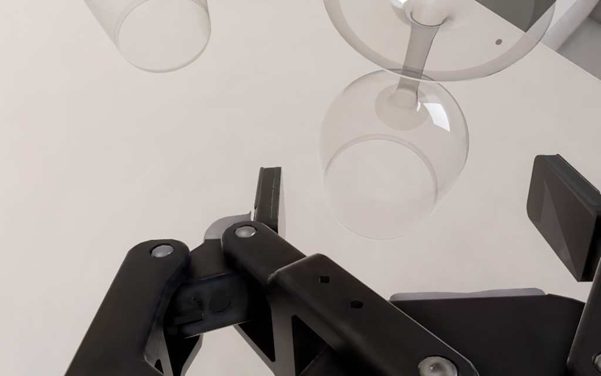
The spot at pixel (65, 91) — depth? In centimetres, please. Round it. 27 cm
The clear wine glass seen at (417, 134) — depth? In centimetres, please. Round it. 17 cm
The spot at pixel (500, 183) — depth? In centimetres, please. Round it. 24 cm
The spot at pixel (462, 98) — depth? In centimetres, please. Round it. 26 cm
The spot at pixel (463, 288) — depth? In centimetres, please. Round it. 22 cm
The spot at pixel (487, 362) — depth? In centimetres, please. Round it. 8 cm
